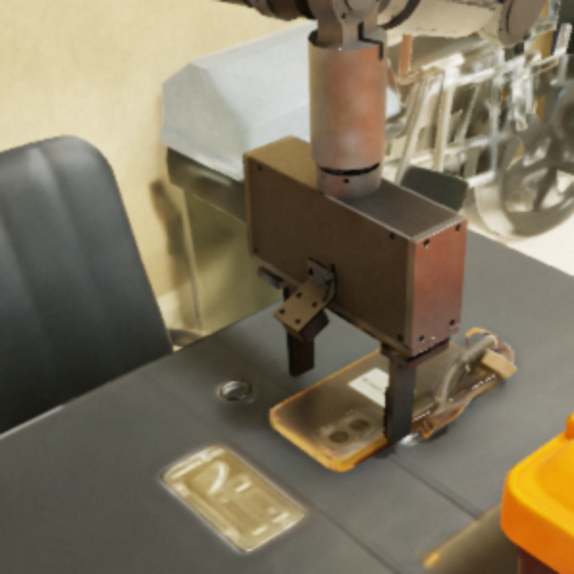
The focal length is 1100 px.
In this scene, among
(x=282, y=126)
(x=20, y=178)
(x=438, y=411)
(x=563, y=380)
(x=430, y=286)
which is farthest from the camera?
(x=282, y=126)

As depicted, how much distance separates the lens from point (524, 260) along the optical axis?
0.999m

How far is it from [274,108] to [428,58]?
0.604 m

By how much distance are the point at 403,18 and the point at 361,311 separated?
197mm

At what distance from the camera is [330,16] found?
2.062 feet

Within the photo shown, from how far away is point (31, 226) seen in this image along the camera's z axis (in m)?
1.110

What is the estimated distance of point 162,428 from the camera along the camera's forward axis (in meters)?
0.804

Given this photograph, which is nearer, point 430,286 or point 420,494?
point 430,286

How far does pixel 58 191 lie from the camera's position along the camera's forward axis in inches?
44.24

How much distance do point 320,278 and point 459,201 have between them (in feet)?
5.235

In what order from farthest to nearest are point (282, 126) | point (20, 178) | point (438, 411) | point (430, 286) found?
point (282, 126) → point (20, 178) → point (438, 411) → point (430, 286)

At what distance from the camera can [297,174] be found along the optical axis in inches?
28.38

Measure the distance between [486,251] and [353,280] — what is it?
341mm

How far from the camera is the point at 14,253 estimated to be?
1.102 meters

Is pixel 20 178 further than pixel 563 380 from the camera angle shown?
Yes

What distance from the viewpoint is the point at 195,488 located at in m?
0.747

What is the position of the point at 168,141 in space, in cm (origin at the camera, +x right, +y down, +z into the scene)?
(-21.4, -26.2, 199.2)

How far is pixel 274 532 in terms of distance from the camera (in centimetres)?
71.2

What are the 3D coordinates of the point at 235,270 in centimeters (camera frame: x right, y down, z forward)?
(-9.6, -3.1, 207.5)

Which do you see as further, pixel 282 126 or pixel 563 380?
pixel 282 126

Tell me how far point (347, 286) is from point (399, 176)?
1.561 m

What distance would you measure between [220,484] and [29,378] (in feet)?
1.445

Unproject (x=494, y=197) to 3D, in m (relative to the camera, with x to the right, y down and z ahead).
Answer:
(0.466, -0.201, 2.520)
